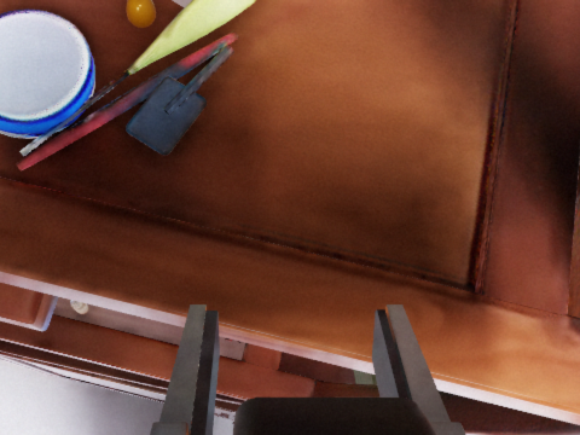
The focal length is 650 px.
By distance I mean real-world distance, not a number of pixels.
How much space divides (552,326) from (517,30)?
0.112 meters

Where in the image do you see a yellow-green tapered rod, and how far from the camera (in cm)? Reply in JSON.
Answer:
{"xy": [179, 30], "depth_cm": 23.2}

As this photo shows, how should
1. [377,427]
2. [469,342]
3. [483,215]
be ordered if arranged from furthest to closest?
[483,215] > [469,342] > [377,427]

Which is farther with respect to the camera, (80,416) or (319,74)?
(80,416)

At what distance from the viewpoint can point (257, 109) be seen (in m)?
0.234

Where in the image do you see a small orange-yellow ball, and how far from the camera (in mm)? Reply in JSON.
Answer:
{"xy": [138, 11], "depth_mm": 231}

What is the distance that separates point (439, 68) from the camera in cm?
24.7

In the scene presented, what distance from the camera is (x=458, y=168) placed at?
23.5 centimetres

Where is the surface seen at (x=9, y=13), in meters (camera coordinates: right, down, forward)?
(-0.098, -0.071, 0.221)

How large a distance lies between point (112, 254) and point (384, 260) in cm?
9.1

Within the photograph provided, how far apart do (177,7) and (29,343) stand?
1.328 feet

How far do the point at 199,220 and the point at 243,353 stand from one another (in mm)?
369

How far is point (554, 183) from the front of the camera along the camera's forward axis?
229 mm

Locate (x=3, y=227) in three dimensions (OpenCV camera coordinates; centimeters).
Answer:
(-9.3, 0.3, 20.5)

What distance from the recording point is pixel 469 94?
0.803 ft

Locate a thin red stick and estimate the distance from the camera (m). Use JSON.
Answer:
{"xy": [112, 111], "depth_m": 0.224}

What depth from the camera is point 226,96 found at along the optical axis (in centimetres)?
23.5

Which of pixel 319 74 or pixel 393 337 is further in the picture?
pixel 319 74

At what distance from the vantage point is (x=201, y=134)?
229mm

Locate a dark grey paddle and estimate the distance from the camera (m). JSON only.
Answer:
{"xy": [156, 122], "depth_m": 0.223}

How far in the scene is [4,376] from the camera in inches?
55.72
